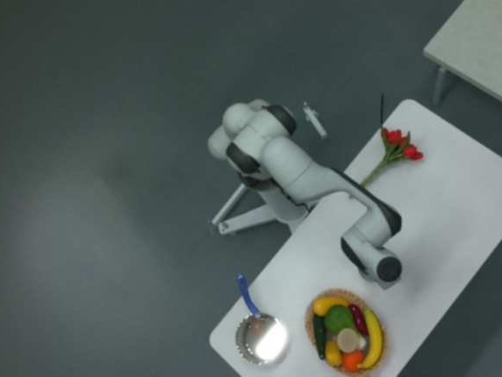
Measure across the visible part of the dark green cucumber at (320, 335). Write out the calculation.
Actual size ≈ 15.1 cm
Edge pixels: (318, 315), (323, 359)
Size in the image = √((323 - 318)² + (359 - 315)²) = 44 px
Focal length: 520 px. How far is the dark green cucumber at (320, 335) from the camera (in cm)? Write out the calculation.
Distance from the camera = focal length × actual size / size in the image = 520 × 15.1 / 44 = 178.5 cm
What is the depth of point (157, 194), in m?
2.949
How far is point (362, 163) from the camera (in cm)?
198.2
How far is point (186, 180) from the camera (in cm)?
293.9
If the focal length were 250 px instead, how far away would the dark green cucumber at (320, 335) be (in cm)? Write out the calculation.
Distance from the camera = focal length × actual size / size in the image = 250 × 15.1 / 44 = 85.8 cm
